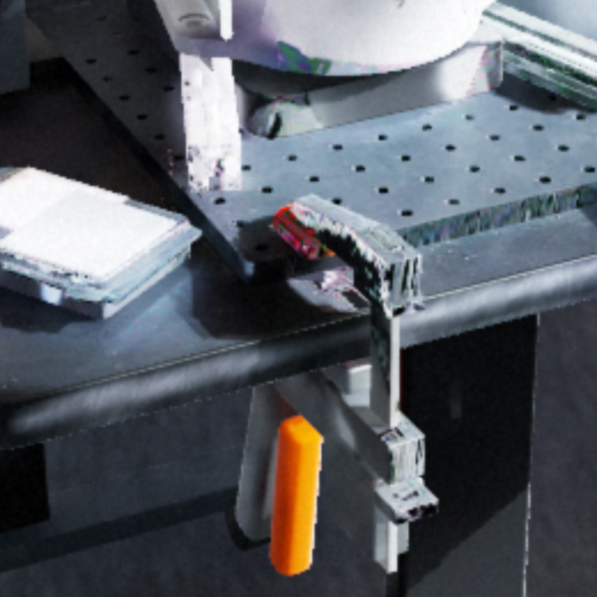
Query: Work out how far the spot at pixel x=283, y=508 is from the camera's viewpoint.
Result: 118.8 cm from the camera.
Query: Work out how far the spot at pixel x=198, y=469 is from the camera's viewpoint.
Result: 236.2 cm from the camera.
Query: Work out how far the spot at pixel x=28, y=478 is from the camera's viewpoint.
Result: 224.9 cm from the camera.
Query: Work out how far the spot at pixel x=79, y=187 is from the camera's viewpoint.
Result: 111.4 cm from the camera.
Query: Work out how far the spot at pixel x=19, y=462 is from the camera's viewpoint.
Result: 223.5 cm from the camera.
